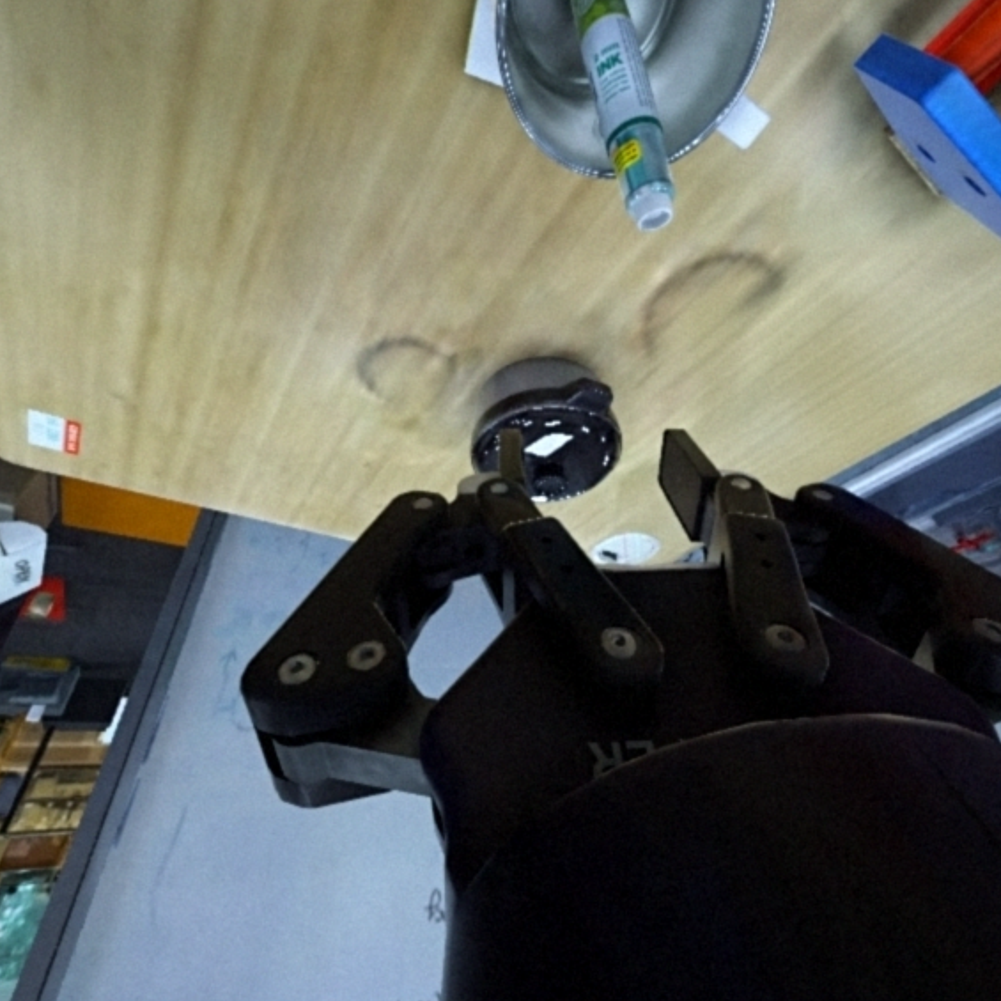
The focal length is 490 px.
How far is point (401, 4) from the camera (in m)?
0.230
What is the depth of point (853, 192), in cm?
31.5
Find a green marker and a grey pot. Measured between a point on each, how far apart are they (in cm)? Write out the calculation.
Green marker: at (613, 84), depth ≈ 17.5 cm
Grey pot: at (528, 374), depth ≈ 38.2 cm
Difference across the image ≈ 8.3 cm
Depth difference = 38.2 - 17.5 = 20.7 cm
Straight-line distance = √(difference across the image² + depth difference²) = √(8.3² + 20.7²) = 22.3 cm
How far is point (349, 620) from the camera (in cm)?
8.2
